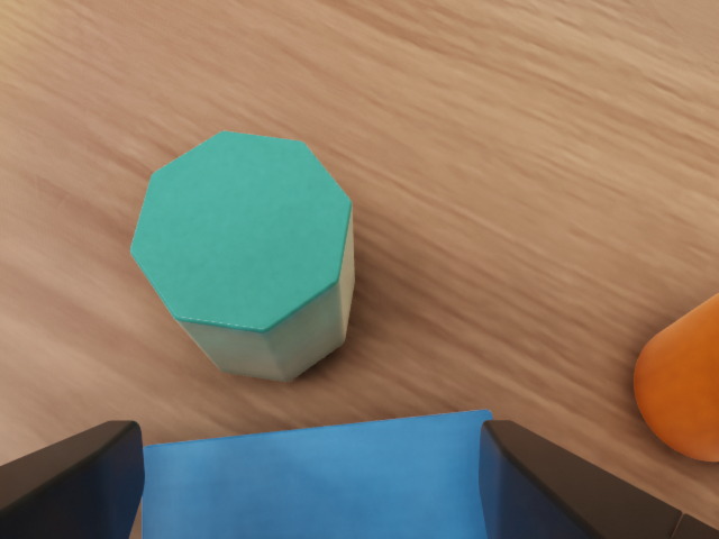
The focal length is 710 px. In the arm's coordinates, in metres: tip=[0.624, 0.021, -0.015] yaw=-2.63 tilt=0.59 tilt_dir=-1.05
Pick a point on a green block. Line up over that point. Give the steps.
Green block: pixel (274, 293)
Where the gripper would land: (319, 468)
Error right in the image ≈ -0.006 m
Error up in the image ≈ 0.025 m
Image right, in the arm's axes = (cos(yaw), sin(yaw)) = (cos(-2.63), sin(-2.63)) = (-0.872, -0.490)
Image up, in the arm's axes = (-sin(yaw), cos(yaw)) = (0.490, -0.872)
Move = error right · image right + error up · image up = -0.006 · (-0.872, -0.490) + 0.025 · (0.490, -0.872) = (0.017, -0.019) m
New position = tip + move = (0.624, 0.021) + (0.017, -0.019) = (0.641, 0.002) m
Distance to move = √(0.017² + (-0.019)²) = 0.025 m
Lined up before moving (within 0.02 m)? 0.025 ≥ 0.02, so no
